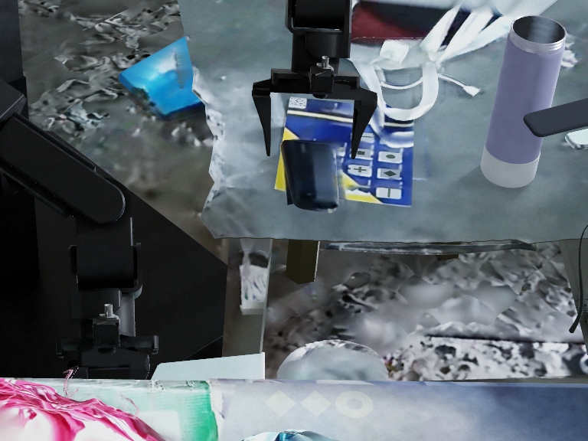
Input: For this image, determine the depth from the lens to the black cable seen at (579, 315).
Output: About 1.54 metres from the camera.
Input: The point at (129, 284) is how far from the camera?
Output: About 1.35 metres.
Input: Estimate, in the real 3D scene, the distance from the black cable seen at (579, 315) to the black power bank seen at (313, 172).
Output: Straight line: 0.36 metres.
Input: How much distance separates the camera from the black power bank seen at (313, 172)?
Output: It's roughly 1.59 metres from the lens.
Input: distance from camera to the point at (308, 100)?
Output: Roughly 1.74 metres.
